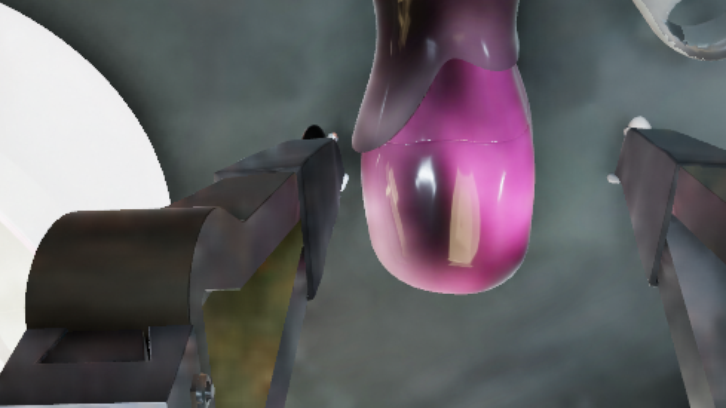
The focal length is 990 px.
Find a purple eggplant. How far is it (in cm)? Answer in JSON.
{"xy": [446, 27], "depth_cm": 17.2}
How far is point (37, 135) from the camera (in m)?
0.176
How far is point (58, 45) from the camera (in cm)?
19.4
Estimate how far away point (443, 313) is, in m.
0.237
